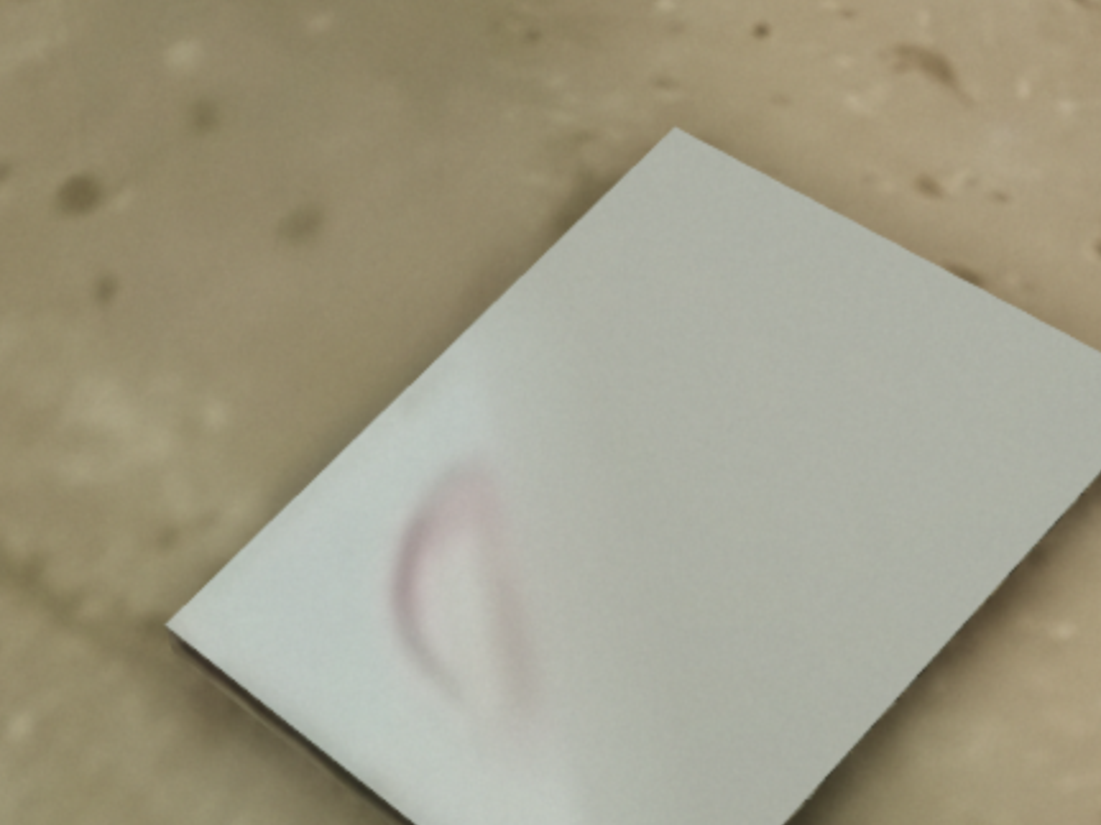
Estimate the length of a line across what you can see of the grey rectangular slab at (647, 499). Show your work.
Real size ≈ 12.8 cm
Endpoints: (462, 333), (886, 714)
Size in pixels = √((886 - 462)² + (714 - 333)²) = 570 px
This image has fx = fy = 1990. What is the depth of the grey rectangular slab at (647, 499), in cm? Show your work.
Distance = focal length × real size / size in pixels = 1990 × 12.8 / 570 = 44.7 cm
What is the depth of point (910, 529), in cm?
44.8
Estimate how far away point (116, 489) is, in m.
0.45
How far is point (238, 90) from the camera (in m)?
0.50
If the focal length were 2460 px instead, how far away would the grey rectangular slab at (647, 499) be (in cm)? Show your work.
Distance = focal length × real size / size in pixels = 2460 × 12.8 / 570 = 55.2 cm
